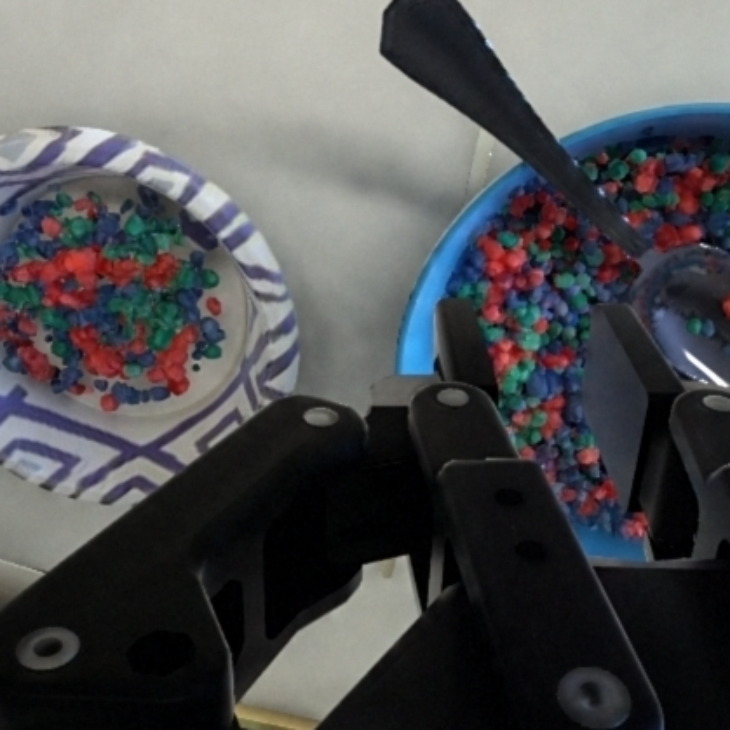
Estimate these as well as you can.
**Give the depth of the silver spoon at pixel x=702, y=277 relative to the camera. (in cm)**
30.7

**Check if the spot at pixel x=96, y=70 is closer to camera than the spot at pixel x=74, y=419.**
yes

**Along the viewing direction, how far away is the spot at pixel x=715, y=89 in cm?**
30.8

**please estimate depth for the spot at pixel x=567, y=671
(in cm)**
7.5

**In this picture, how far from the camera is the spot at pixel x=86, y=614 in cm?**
8.6

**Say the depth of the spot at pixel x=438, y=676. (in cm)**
8.3

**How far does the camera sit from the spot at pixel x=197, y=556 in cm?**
9.4

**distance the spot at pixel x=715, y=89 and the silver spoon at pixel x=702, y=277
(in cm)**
6.4

